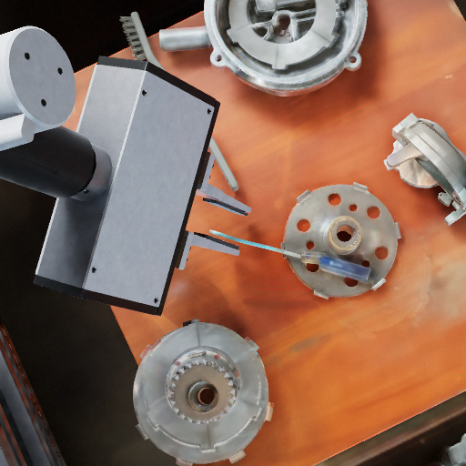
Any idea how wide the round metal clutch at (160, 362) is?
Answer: ~0.084 metres
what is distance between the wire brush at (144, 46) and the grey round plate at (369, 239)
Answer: ~0.233 metres
